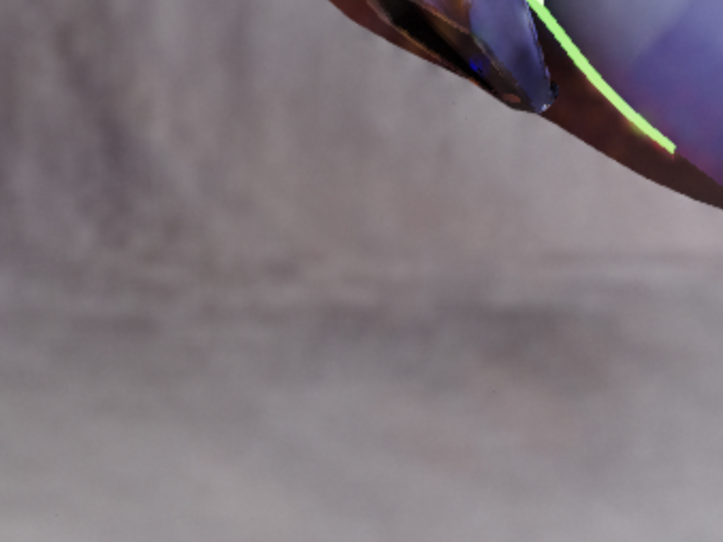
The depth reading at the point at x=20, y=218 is 733 mm.
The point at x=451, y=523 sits 704 mm from the camera.
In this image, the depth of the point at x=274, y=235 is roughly 729 mm.
